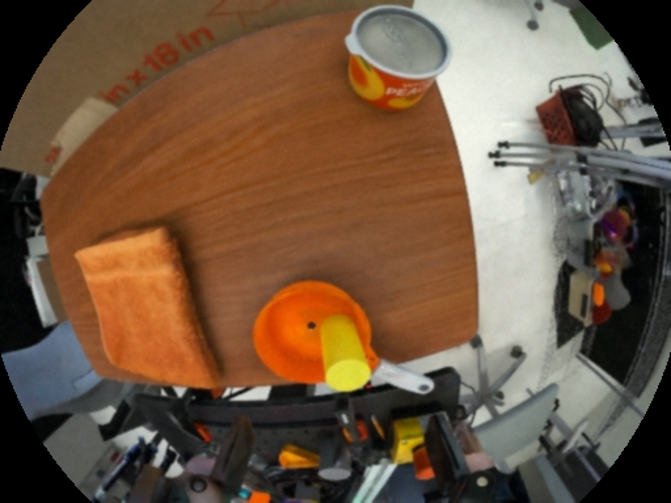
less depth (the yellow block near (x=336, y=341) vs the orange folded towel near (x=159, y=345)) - The yellow block
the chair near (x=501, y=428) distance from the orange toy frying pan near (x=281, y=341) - 39.7 in
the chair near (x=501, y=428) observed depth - 23.5 in
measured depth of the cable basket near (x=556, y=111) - 25.4 in
